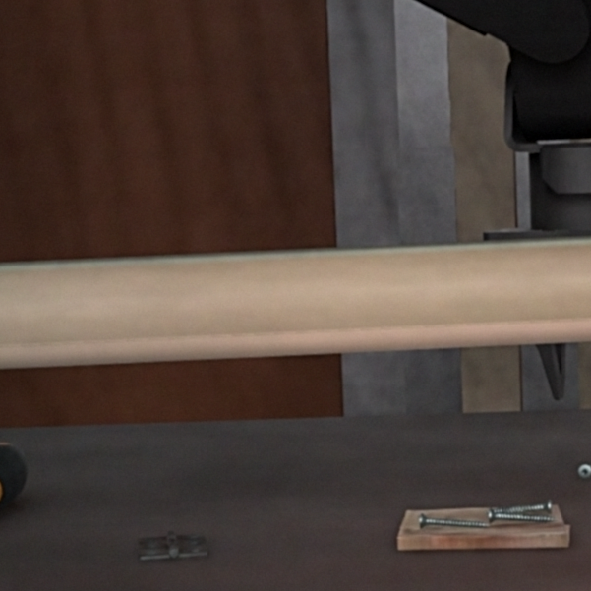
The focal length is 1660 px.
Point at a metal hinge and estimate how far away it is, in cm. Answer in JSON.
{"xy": [191, 542], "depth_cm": 82.9}
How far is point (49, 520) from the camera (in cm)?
90.9
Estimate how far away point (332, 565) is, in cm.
77.7
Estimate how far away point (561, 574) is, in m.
0.745
